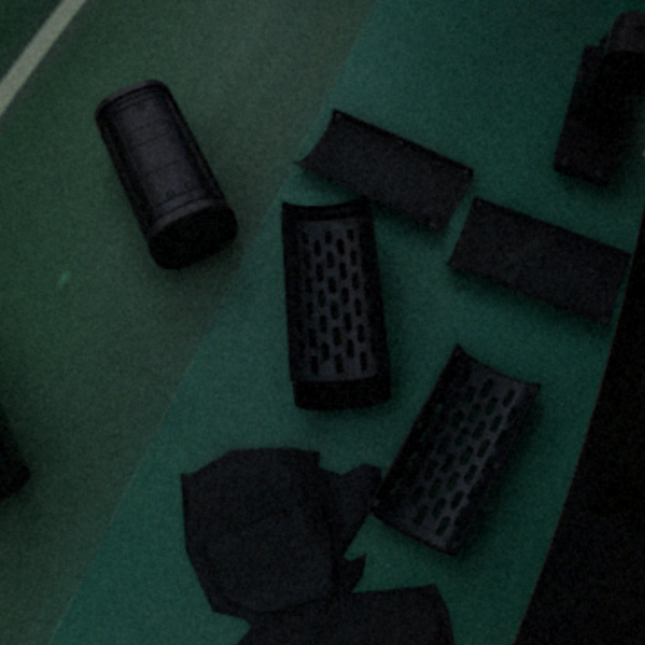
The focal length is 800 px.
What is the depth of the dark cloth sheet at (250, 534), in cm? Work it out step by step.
Physical size ≈ 16.4 cm
Edges: (184, 538), (359, 530)
Size in pixels = √((359 − 184)² + (538 − 530)²) = 175 px
Depth = focal length × physical size / size in pixels = 800 × 16.4 / 175 = 75.0 cm
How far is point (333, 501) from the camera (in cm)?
72.7
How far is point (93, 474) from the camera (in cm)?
78.4
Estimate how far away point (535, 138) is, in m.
0.868
